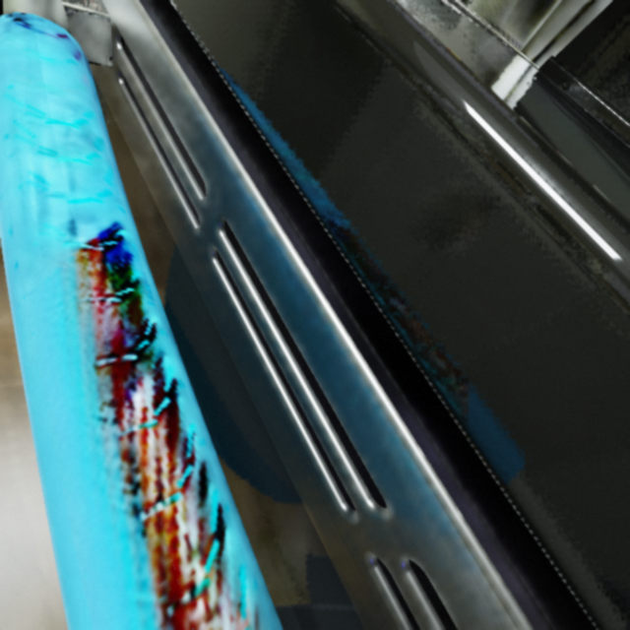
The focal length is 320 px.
pixel 358,418 or pixel 153,32 farther away: pixel 153,32
depth at pixel 518,535: 0.074 m
less depth (pixel 504,498 vs pixel 225,179): pixel 504,498
pixel 351,220 camera depth: 0.070 m
pixel 273,0 camera distance: 0.072 m
